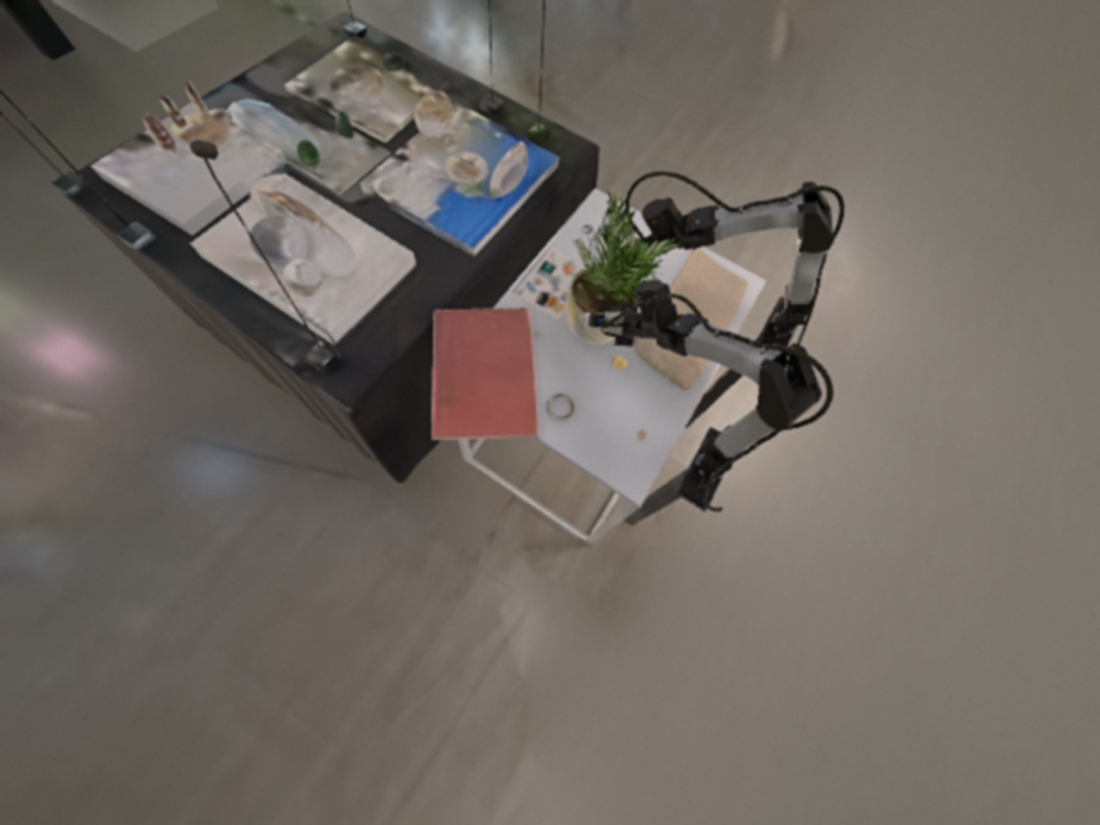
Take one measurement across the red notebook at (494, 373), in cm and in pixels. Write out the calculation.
Actual size ≈ 25.9 cm
Opposite edges: (433, 375), (534, 372)
Apparent size = √((534 − 433)² + (375 − 372)²) = 101 px
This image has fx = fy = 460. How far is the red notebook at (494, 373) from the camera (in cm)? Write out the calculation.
Distance = focal length × actual size / apparent size = 460 × 25.9 / 101 = 118.0 cm
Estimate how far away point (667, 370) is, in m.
1.24
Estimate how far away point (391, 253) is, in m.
1.29
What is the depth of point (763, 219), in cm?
100.3
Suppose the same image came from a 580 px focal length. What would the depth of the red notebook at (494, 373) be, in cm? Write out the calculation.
Distance = focal length × actual size / apparent size = 580 × 25.9 / 101 = 148.7 cm
